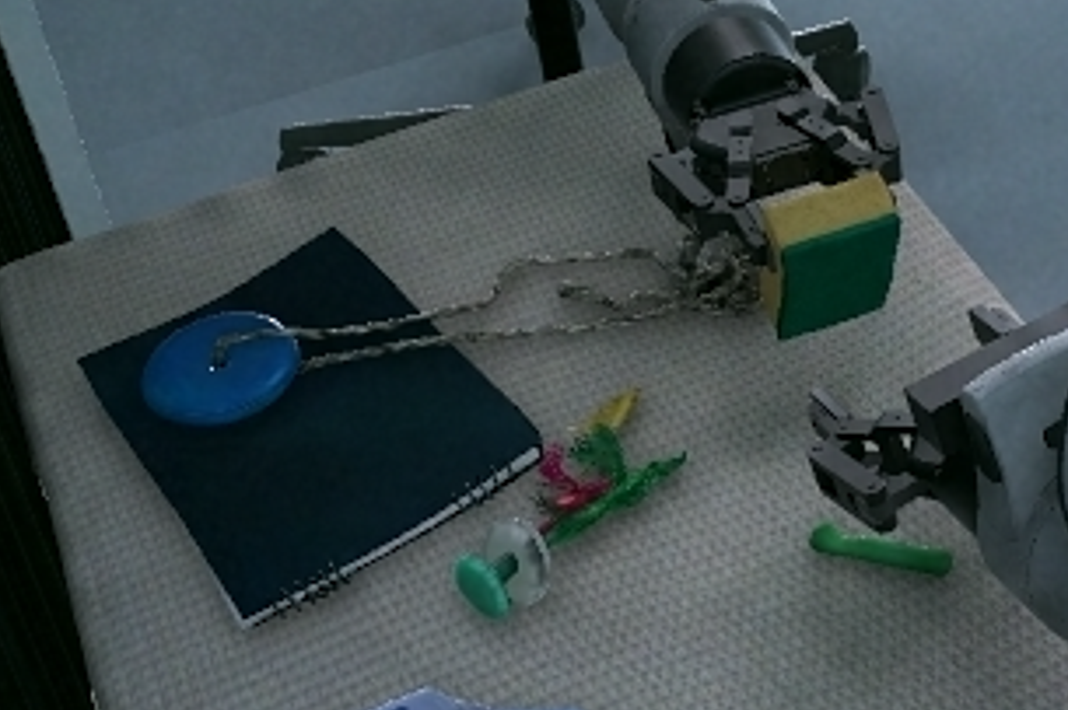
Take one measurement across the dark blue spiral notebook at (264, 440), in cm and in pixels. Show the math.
True span ≈ 19.2 cm
Edges: (165, 499), (425, 346)
Apparent span = √((425 − 165)² + (499 − 346)²) = 302 px
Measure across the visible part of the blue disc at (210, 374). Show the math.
True span ≈ 10.0 cm
Edges: (147, 406), (288, 336)
Apparent span = √((288 − 147)² + (406 − 336)²) = 157 px
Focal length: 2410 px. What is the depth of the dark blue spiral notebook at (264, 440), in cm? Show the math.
Depth = focal length × true span ÷ apparent span = 2410 × 19.2 ÷ 302 = 153.2 cm
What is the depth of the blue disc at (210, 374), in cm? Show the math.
Depth = focal length × true span ÷ apparent span = 2410 × 10.0 ÷ 157 = 153.5 cm
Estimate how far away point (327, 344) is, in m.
1.550
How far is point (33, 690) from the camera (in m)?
2.080
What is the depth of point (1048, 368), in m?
1.014
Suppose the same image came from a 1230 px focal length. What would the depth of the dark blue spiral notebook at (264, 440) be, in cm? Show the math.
Depth = focal length × true span ÷ apparent span = 1230 × 19.2 ÷ 302 = 78.2 cm
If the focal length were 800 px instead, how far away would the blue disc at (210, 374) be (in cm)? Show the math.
Depth = focal length × true span ÷ apparent span = 800 × 10.0 ÷ 157 = 51.0 cm
